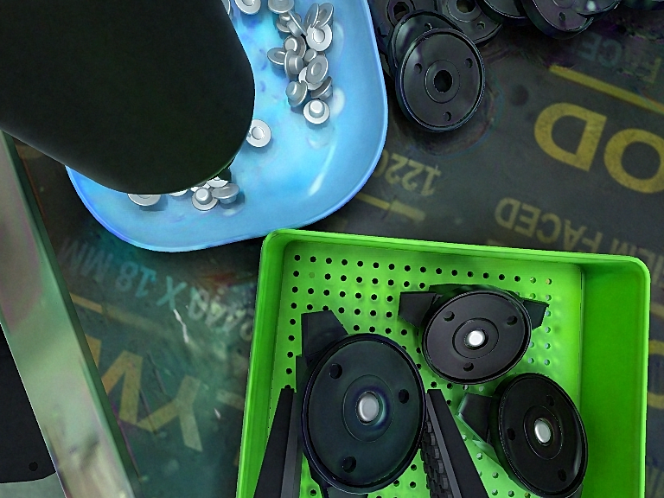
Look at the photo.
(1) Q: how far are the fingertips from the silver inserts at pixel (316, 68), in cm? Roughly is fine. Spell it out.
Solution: Fifteen centimetres
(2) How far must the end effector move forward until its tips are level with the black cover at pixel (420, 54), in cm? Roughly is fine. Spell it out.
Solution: Nine centimetres
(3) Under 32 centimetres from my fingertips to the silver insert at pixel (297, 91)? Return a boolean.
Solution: True
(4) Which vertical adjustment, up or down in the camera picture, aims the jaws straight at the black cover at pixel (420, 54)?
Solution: Up
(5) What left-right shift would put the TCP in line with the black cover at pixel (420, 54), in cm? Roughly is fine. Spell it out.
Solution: Right: three centimetres
